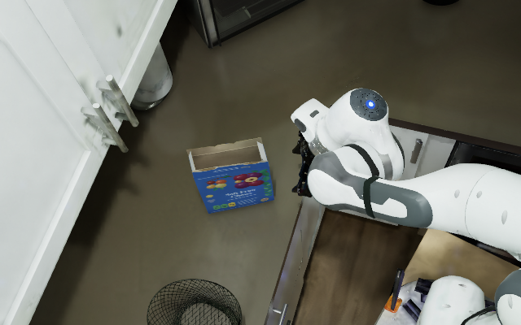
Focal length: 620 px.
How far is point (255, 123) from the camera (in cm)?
164.7
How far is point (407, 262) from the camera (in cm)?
237.7
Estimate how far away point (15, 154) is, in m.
0.89
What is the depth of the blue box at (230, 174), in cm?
135.4
